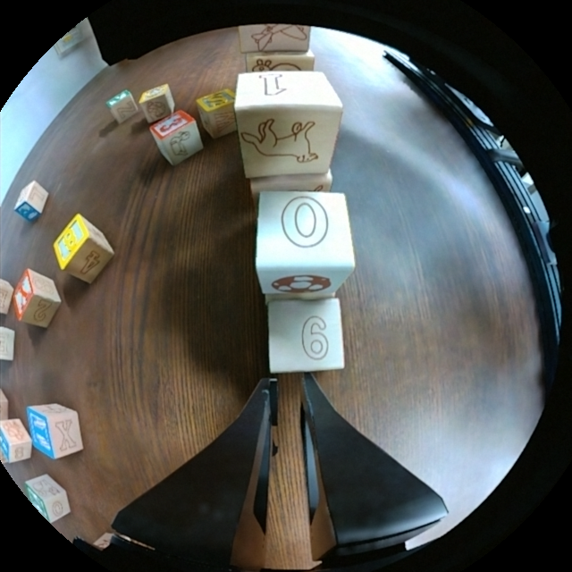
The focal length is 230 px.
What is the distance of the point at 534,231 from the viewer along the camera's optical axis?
13.1 centimetres

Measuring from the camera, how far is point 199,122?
0.172m

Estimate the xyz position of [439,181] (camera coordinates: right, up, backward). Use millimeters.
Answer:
(136, 92, -159)

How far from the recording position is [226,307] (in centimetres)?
12.3

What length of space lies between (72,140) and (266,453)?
421 millimetres

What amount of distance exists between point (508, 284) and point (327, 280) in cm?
18.7

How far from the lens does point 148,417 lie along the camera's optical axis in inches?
4.05

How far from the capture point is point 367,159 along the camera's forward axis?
160 mm

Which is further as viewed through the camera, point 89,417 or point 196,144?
point 196,144

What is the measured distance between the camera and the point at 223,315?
122mm

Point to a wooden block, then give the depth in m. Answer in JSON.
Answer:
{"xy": [302, 222], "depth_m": 0.071}

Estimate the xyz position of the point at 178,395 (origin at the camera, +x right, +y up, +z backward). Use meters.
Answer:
(-0.060, -0.061, -0.108)

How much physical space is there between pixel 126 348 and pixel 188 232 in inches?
3.26

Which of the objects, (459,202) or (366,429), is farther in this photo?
(459,202)

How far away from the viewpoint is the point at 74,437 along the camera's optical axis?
0.085 meters

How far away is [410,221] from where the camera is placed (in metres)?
0.144

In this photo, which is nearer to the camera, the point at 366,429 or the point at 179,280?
the point at 366,429

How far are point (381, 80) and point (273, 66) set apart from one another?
0.952ft
